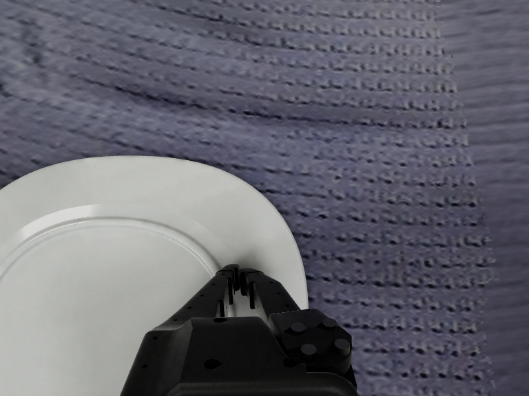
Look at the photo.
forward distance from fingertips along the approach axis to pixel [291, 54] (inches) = 3
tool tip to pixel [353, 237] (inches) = 2
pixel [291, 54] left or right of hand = right
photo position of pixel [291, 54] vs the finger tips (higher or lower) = higher
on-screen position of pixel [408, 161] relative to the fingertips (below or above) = above
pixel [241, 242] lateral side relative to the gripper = left
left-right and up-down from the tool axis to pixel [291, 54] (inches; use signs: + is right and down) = (1, -4)
